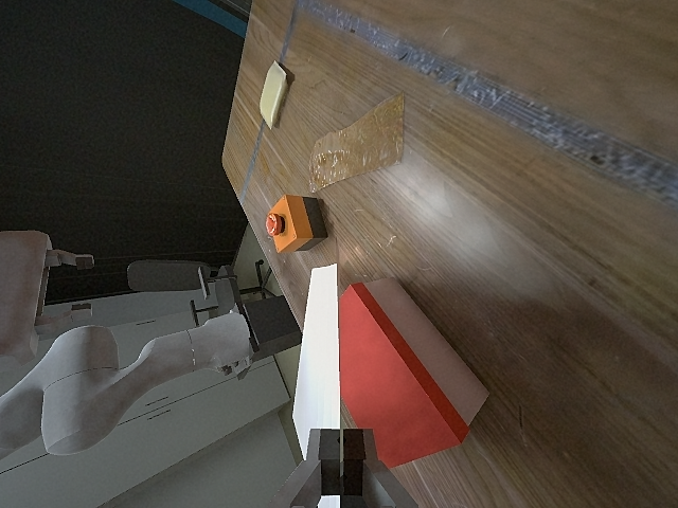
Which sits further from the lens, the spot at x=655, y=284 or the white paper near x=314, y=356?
The white paper near x=314, y=356.

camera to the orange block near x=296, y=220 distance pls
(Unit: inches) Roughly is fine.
Estimated at 15 in.

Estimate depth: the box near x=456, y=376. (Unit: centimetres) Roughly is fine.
Close to 23 cm.

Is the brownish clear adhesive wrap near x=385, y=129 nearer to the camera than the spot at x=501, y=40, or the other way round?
the spot at x=501, y=40

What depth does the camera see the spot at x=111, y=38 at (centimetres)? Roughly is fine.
Roughly 121 cm from the viewpoint.

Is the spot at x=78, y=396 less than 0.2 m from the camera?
No.

